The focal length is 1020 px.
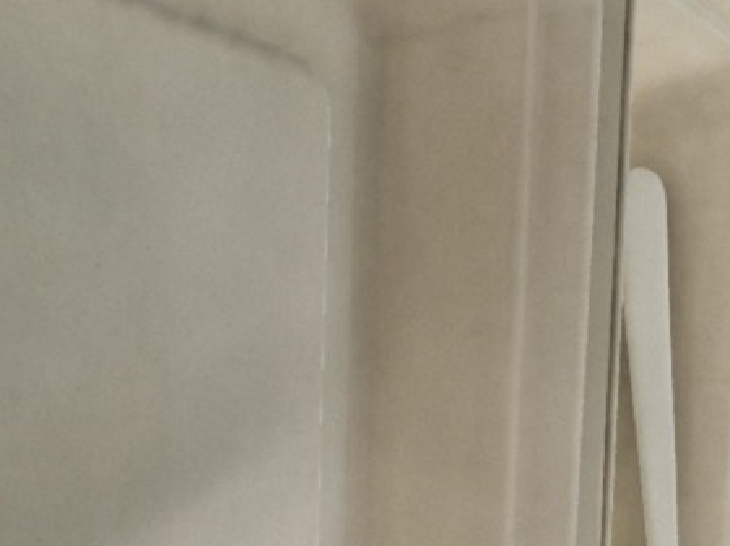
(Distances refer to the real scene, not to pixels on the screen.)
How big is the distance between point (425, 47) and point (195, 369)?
7.2 centimetres

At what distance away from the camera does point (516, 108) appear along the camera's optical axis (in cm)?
16.4

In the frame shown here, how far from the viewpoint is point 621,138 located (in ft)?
0.560

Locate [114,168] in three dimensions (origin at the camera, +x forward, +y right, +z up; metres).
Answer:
(0.104, -0.026, 0.011)

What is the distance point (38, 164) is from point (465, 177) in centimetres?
8.5

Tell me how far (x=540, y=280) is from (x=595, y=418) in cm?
2.5

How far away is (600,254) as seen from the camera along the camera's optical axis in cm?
17.1

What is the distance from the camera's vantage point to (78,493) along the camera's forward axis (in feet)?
0.328

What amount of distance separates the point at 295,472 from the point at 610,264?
65 millimetres

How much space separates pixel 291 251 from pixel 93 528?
0.051 metres

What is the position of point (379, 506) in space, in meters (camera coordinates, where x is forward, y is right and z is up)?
(0.167, 0.002, -0.038)

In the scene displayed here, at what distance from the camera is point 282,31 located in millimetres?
140

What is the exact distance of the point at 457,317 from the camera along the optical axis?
0.165 meters

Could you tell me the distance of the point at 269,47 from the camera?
13.5 cm

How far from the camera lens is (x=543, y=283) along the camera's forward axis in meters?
0.167

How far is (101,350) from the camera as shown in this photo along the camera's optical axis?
103mm

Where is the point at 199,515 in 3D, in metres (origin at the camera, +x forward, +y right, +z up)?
(0.120, -0.020, -0.029)
